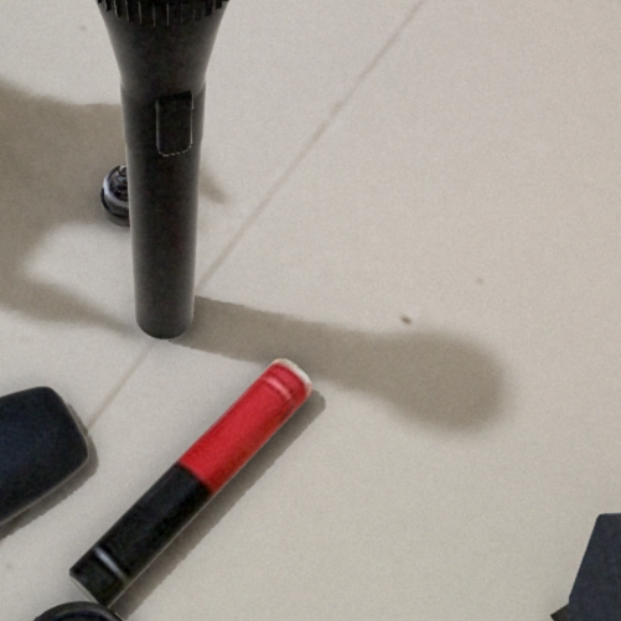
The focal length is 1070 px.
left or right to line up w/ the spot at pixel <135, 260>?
Left
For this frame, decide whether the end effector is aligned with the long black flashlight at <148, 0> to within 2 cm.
No
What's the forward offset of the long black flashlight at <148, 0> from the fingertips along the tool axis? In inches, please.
8.6 in
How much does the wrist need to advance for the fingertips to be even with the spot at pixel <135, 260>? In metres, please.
0.305 m
